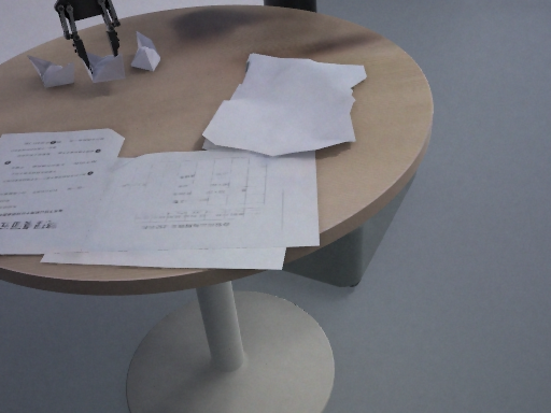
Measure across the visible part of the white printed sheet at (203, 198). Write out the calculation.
Physical size ≈ 28.9 cm
Edges: (100, 201), (317, 196)
Size in the image = √((317 − 100)² + (201 − 196)²) = 217 px
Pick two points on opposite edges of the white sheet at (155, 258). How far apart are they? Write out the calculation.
Physical size ≈ 29.3 cm
Edges: (42, 258), (283, 258)
Size in the image = 283 − 42 = 241 px
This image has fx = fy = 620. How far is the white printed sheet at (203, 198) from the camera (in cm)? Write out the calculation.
Distance = focal length × physical size / size in the image = 620 × 28.9 / 217 = 82.6 cm
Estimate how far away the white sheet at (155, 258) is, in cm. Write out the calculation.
Distance = focal length × physical size / size in the image = 620 × 29.3 / 241 = 75.4 cm
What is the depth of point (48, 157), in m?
0.93
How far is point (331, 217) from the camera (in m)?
0.77
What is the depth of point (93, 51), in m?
1.22
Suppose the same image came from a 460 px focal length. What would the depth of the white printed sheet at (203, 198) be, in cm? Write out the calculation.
Distance = focal length × physical size / size in the image = 460 × 28.9 / 217 = 61.3 cm
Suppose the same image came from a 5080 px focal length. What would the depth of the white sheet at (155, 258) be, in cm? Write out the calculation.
Distance = focal length × physical size / size in the image = 5080 × 29.3 / 241 = 617.6 cm
